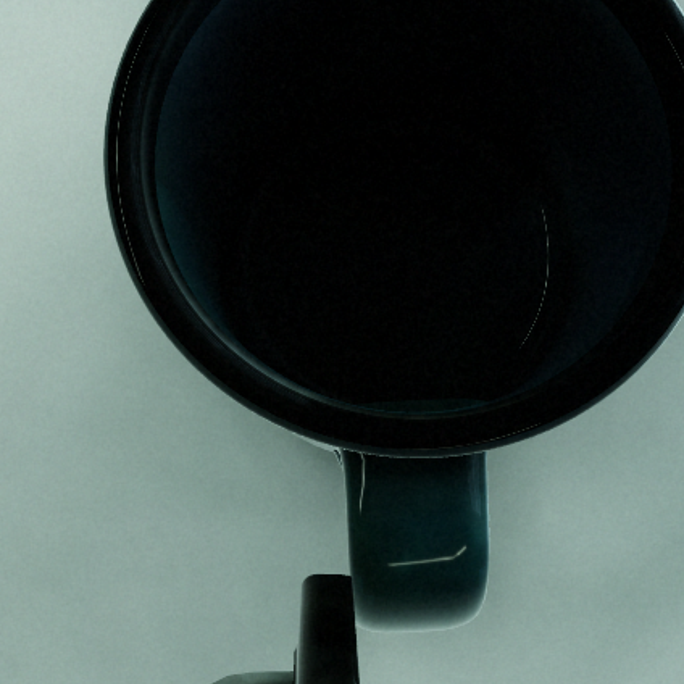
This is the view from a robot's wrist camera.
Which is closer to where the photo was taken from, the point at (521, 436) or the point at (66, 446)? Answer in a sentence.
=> The point at (521, 436) is nearer.
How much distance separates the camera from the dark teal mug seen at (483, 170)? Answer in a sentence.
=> I'd estimate 10.8 inches.
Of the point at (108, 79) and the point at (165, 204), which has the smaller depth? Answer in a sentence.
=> The point at (165, 204) is closer to the camera.
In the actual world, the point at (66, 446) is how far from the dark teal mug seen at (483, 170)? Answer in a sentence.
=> I get 4.8 inches.
